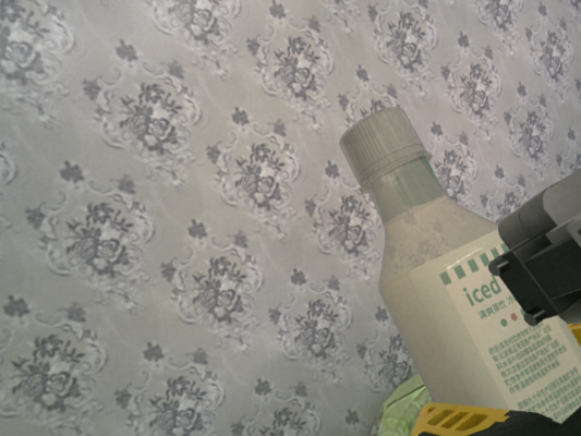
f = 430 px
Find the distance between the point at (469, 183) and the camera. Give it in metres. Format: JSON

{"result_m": 0.403}

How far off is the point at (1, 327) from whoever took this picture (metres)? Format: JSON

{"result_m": 0.259}

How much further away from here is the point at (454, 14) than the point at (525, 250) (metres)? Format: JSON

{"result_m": 0.261}

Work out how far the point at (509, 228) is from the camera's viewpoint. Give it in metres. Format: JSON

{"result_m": 0.144}

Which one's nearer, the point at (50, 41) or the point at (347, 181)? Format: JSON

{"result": "point at (50, 41)"}

